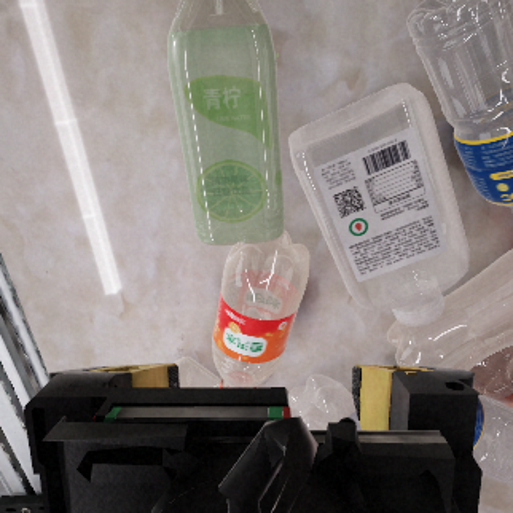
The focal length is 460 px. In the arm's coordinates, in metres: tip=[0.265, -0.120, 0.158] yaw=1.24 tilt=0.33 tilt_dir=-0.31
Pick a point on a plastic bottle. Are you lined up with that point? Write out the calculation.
Plastic bottle: pixel (246, 308)
Where the gripper would land: (266, 267)
Gap right in the picture ≈ -0.014 m
Gap up in the picture ≈ -0.028 m
Picture right, in the arm's axes = (cos(yaw), sin(yaw)) = (cos(1.24), sin(1.24)) = (0.325, 0.946)
Picture up, in the arm's axes = (-sin(yaw), cos(yaw)) = (-0.946, 0.325)
Move = gap right × picture right + gap up × picture up = -0.014 × (0.325, 0.946) + (-0.028) × (-0.946, 0.325) = (0.022, -0.022) m
Target = tip + move = (0.265, -0.120) + (0.022, -0.022) = (0.287, -0.142) m
Length of the move = √(0.022² + (-0.022)²) = 0.031 m
Lined up (within 0.02 m)? 0.031 ≥ 0.02, so no
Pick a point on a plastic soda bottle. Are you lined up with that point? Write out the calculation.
Plastic soda bottle: pixel (499, 319)
Where the gripper would land: (266, 267)
Gap right in the picture ≈ 0.158 m
Gap up in the picture ≈ -0.040 m
Picture right, in the arm's axes = (cos(yaw), sin(yaw)) = (cos(1.24), sin(1.24)) = (0.325, 0.946)
Picture up, in the arm's axes = (-sin(yaw), cos(yaw)) = (-0.946, 0.325)
Move = gap right × picture right + gap up × picture up = 0.158 × (0.325, 0.946) + (-0.040) × (-0.946, 0.325) = (0.089, 0.136) m
Target = tip + move = (0.265, -0.120) + (0.089, 0.136) = (0.354, 0.016) m
Length of the move = √(0.089² + 0.136²) = 0.163 m
Lined up (within 0.02 m)? 0.163 ≥ 0.02, so no
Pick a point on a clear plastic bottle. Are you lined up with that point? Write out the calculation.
Clear plastic bottle: pixel (394, 161)
Where the gripper would land: (266, 267)
Gap right in the picture ≈ 0.072 m
Gap up in the picture ≈ 0.069 m
Picture right, in the arm's axes = (cos(yaw), sin(yaw)) = (cos(1.24), sin(1.24)) = (0.325, 0.946)
Picture up, in the arm's axes = (-sin(yaw), cos(yaw)) = (-0.946, 0.325)
Move = gap right × picture right + gap up × picture up = 0.072 × (0.325, 0.946) + 0.069 × (-0.946, 0.325) = (-0.042, 0.091) m
Target = tip + move = (0.265, -0.120) + (-0.042, 0.091) = (0.223, -0.029) m
Length of the move = √((-0.042)² + 0.091²) = 0.100 m
Lined up (within 0.02 m)? 0.100 ≥ 0.02, so no
